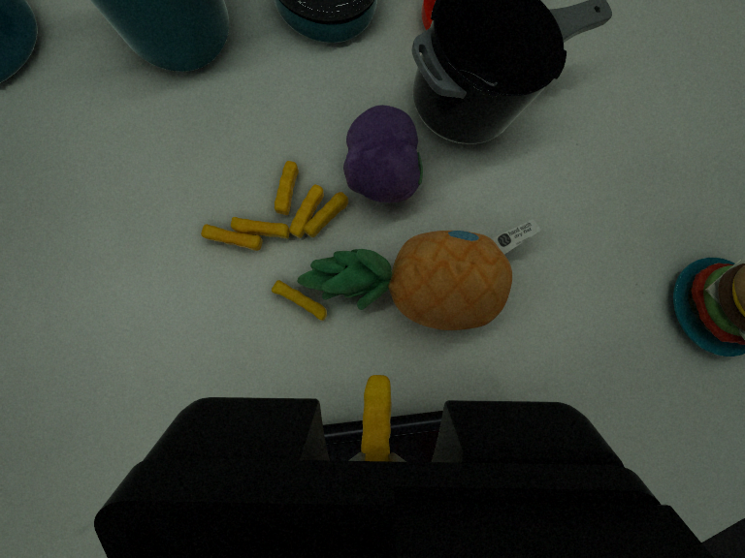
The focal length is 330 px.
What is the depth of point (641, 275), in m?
0.34
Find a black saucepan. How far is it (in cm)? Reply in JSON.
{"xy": [452, 90], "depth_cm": 26.1}
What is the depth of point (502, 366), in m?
0.31
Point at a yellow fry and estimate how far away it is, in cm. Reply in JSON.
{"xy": [376, 400], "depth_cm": 15.5}
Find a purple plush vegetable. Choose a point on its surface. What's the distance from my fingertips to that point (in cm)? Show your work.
Where the fingertips would meet: at (375, 461), depth ≈ 14.6 cm
Purple plush vegetable: at (390, 148), depth ≈ 27.2 cm
Ahead = object depth - fingertip depth = 27.2 - 14.6 = 12.6 cm
Right of the fingertips ≈ 1.4 cm
Down from the fingertips ≈ -18.8 cm
Straight-line distance = √(ahead² + right² + down²) = √(12.6² + 1.4² + (-18.8)²) = 22.7 cm
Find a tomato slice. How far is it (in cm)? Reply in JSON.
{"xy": [728, 337], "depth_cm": 30.4}
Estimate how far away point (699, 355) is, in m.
0.33
